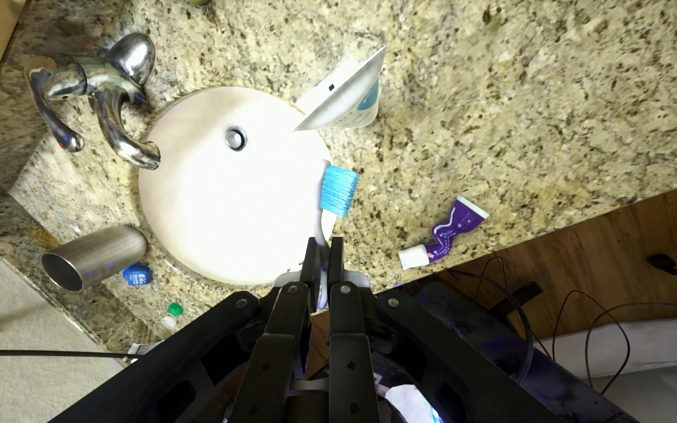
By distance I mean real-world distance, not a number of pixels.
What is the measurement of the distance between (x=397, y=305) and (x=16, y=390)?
2.379ft

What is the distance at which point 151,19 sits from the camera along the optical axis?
0.286 metres

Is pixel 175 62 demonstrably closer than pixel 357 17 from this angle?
No

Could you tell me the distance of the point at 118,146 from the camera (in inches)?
10.80

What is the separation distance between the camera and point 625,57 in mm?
217

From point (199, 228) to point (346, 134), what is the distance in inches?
17.46

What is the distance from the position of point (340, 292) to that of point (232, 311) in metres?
0.040

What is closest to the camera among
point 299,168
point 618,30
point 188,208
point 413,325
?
point 413,325

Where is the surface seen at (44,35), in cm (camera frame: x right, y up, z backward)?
(-35.7, 21.4, -26.3)

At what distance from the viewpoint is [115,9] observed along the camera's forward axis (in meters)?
0.282

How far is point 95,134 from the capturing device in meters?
0.369

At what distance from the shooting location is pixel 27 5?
23.2 cm

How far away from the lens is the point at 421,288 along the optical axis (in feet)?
1.635

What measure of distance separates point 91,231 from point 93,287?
148 millimetres

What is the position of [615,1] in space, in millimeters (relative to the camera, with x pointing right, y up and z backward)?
(262, 199, -205)

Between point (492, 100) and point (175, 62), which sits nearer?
point (492, 100)

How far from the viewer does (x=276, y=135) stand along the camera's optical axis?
18.09 inches
